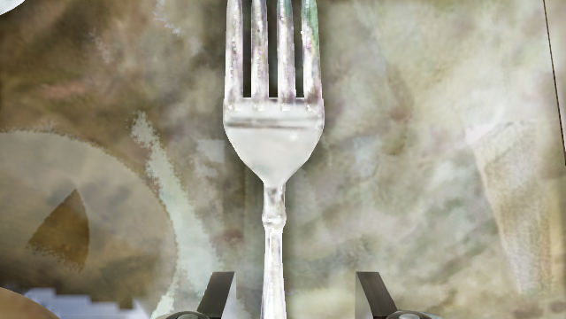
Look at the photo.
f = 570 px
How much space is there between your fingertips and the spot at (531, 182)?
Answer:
8.6 cm
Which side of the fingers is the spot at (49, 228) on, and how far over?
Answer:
left: 8.2 cm
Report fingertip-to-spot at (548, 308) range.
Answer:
10.0 cm
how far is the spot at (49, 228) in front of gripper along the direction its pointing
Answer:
1.3 cm
